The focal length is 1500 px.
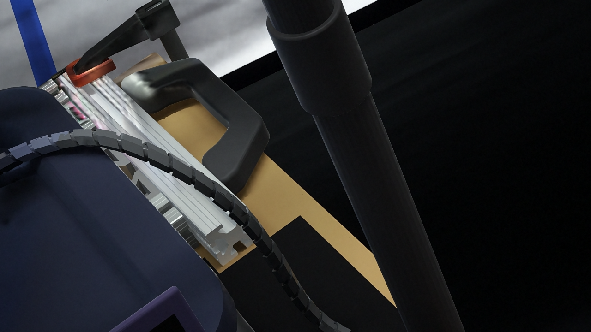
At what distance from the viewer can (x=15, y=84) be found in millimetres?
1535

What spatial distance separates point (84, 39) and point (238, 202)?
2.067 feet

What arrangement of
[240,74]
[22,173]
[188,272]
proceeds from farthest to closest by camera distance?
[240,74]
[22,173]
[188,272]

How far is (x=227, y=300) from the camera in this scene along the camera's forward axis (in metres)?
0.840

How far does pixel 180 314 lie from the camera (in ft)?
2.242

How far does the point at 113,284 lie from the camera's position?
0.888 m

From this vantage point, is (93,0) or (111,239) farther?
(93,0)

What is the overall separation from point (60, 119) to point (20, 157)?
0.131 feet

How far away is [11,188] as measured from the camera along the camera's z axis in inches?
38.50

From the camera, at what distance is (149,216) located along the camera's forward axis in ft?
2.948

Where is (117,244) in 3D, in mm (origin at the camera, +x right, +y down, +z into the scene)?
(-105, 47, 892)

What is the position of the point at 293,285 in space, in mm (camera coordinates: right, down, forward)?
(-1, 81, 1022)

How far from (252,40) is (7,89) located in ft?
1.520

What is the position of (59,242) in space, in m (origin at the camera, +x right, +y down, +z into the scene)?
(-0.145, 0.047, 0.928)

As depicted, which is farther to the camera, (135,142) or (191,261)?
(135,142)

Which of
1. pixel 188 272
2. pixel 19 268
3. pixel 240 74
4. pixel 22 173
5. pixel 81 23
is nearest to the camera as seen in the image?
pixel 188 272

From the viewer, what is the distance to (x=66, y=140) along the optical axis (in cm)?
95.4

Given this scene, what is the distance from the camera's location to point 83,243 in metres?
0.921

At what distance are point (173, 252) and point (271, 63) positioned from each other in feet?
1.969

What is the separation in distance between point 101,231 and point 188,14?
0.647 meters

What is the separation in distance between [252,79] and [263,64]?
0.71 inches

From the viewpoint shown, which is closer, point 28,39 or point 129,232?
point 129,232

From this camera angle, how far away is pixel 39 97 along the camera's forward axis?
3.322 feet
